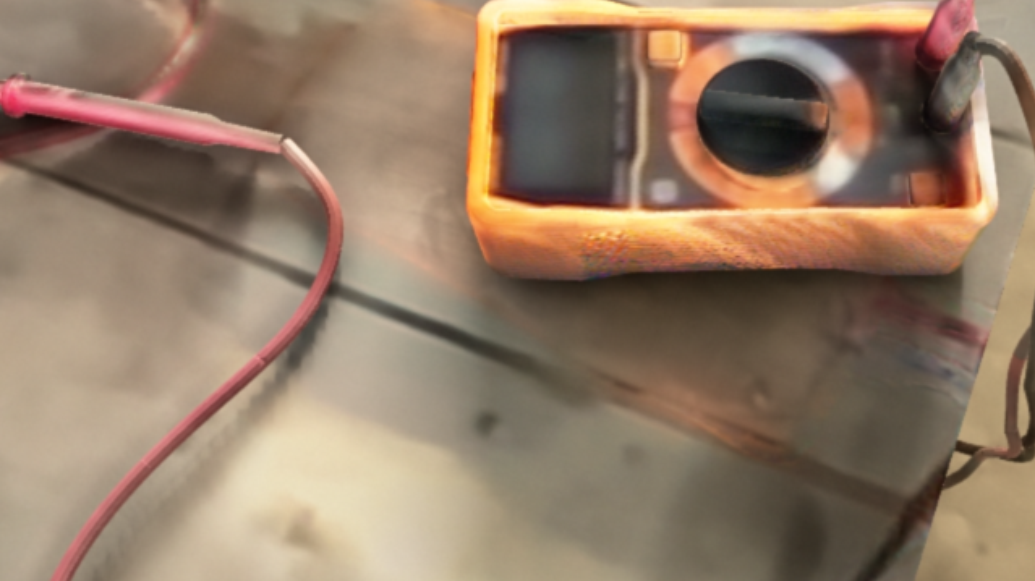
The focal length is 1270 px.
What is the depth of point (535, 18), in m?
0.329
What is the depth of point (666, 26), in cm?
33.0
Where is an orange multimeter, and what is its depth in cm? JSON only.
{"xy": [854, 127], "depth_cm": 32.0}
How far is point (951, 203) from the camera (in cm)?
31.2
